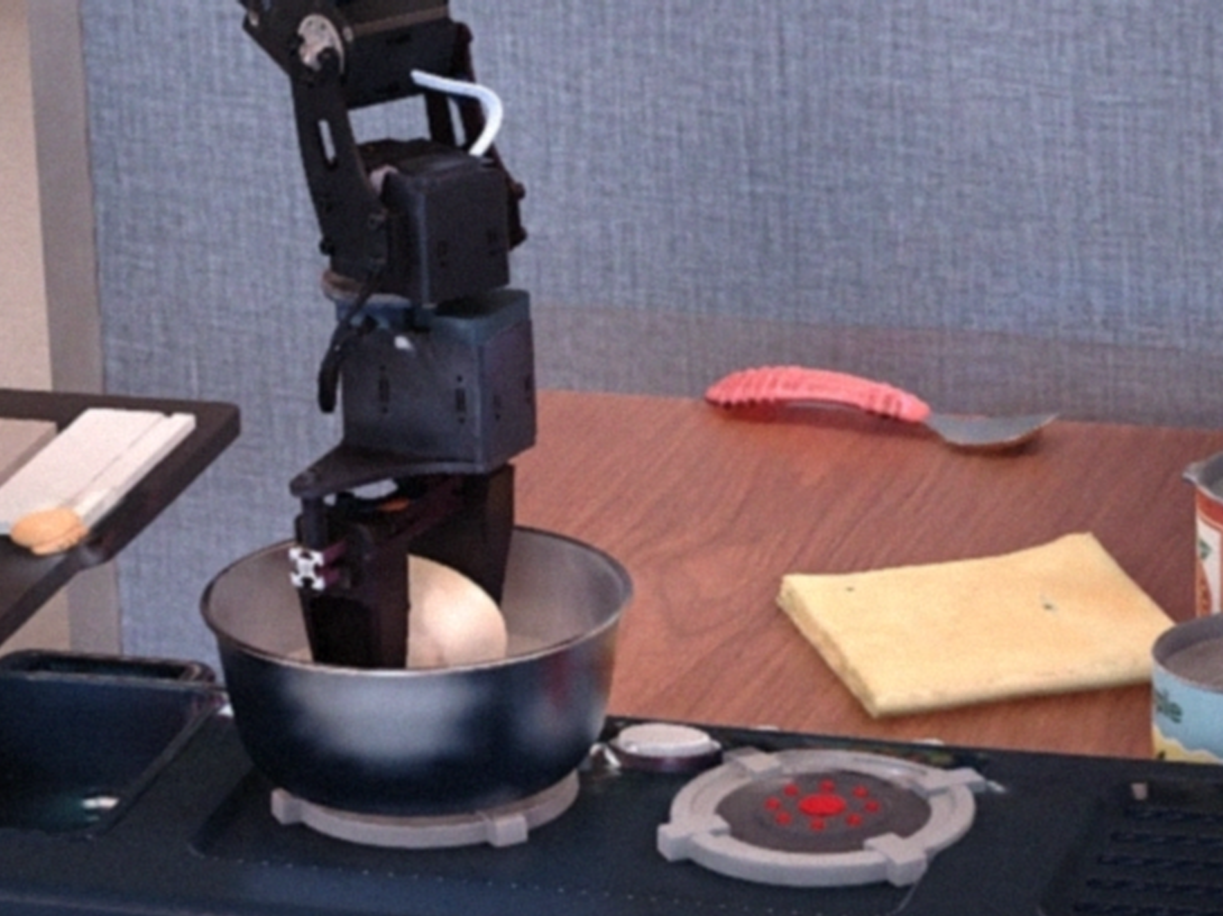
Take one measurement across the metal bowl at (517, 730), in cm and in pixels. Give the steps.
Physical span: about 10.6 cm
Edges: (224, 684), (614, 664)
Span in pixels = sqrt((614 - 224)^2 + (684 - 664)^2) = 391 px
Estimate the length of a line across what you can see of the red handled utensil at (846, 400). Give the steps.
Physical span: about 11.5 cm
Edges: (720, 381), (1038, 431)
Span in pixels = sqrt((1038 - 720)^2 + (431 - 381)^2) = 322 px
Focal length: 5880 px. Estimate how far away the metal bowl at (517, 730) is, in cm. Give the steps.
Depth = focal length * physical span / span in pixels = 5880 * 10.6 / 391 = 159.4 cm
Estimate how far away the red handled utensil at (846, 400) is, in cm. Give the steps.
Depth = focal length * physical span / span in pixels = 5880 * 11.5 / 322 = 210.0 cm
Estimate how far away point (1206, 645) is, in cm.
167.9
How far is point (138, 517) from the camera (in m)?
1.993
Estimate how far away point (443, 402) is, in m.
1.561
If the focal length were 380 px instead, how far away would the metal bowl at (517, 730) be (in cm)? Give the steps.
Depth = focal length * physical span / span in pixels = 380 * 10.6 / 391 = 10.3 cm
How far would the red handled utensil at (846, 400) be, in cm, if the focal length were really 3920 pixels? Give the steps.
Depth = focal length * physical span / span in pixels = 3920 * 11.5 / 322 = 140.0 cm
